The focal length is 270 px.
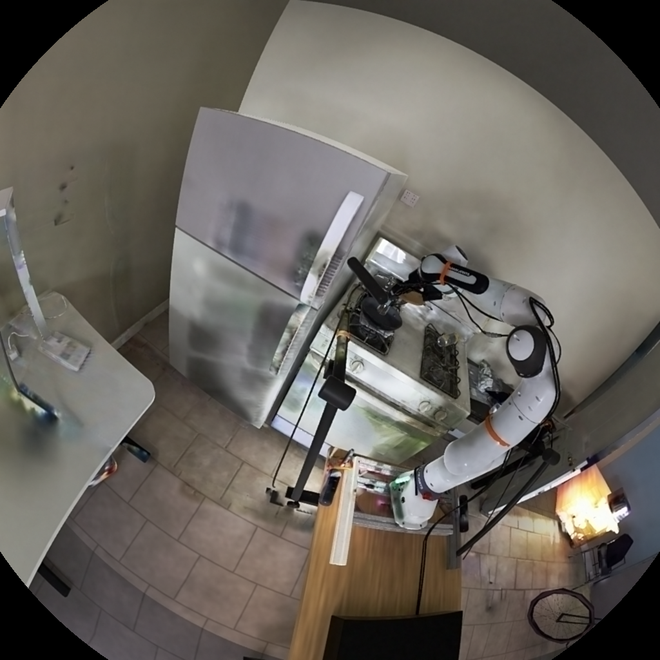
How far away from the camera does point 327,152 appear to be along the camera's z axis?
2.094 feet

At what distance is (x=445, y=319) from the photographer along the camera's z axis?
1.46 metres

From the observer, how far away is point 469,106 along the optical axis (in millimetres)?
966

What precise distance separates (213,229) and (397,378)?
92.1cm

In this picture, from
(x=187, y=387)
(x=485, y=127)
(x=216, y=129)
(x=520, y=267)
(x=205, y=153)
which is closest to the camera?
(x=216, y=129)

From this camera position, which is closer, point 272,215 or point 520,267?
point 272,215

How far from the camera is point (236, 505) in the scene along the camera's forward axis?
1.20m

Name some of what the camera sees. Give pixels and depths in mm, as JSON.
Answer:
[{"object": "desk lamp", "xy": [58, 345], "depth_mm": 643}, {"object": "refrigerator", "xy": [245, 194], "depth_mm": 784}]

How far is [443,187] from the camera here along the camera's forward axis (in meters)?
1.27

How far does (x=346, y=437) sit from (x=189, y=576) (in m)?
1.13

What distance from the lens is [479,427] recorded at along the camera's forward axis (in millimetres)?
609

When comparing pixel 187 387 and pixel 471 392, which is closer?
pixel 471 392

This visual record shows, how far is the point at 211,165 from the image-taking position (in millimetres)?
767

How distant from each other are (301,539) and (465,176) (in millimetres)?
2166

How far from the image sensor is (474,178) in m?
1.19

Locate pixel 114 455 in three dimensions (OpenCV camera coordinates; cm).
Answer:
(-117.5, 68.3, 105.6)

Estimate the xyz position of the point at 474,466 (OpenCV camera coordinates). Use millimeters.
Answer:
(361, 340, 559)

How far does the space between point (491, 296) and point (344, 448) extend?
3.824 feet
